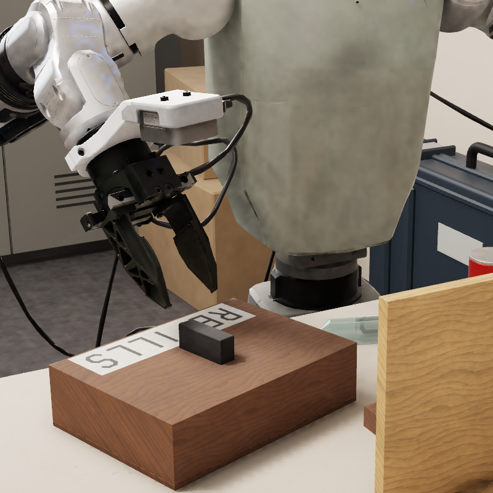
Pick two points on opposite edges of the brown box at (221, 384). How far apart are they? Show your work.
Actual span ≈ 20.4 cm
Edge pixels: (82, 435), (348, 339)
Apparent span = √((348 - 82)² + (435 - 339)²) = 283 px
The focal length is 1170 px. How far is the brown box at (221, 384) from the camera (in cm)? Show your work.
Distance from the camera = focal length · actual span / apparent span = 1170 · 20.4 / 283 = 84.3 cm
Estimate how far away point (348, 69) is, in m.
1.050
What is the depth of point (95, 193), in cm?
85.0
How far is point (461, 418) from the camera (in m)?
0.723
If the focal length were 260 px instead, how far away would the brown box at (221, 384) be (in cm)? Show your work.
Distance from the camera = focal length · actual span / apparent span = 260 · 20.4 / 283 = 18.7 cm
